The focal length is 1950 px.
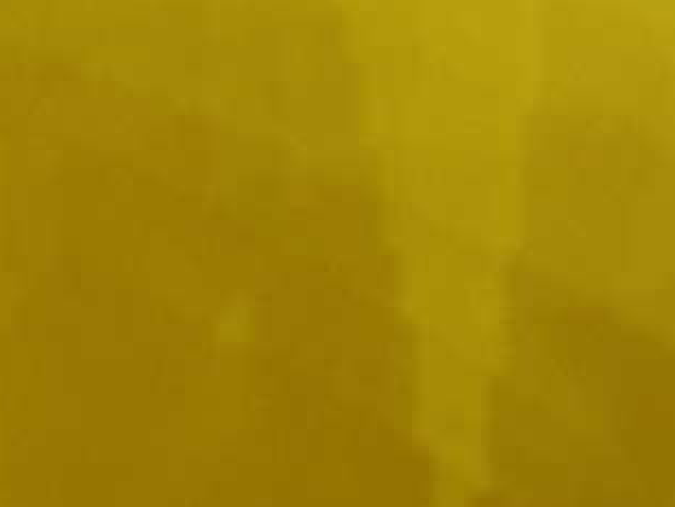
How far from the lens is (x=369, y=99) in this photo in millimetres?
79

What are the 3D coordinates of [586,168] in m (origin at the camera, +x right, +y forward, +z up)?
(0.010, 0.079, 0.003)

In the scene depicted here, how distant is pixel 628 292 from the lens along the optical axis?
8.2 cm

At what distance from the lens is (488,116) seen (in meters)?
0.079

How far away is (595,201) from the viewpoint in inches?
3.15

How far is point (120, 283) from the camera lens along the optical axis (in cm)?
8.4

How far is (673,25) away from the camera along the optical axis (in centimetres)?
7.4

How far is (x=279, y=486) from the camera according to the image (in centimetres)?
9.4

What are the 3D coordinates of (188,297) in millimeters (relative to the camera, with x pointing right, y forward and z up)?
(-7, 85, -2)

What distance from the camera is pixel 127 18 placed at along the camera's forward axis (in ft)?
0.245

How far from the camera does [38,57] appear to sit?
0.245 feet
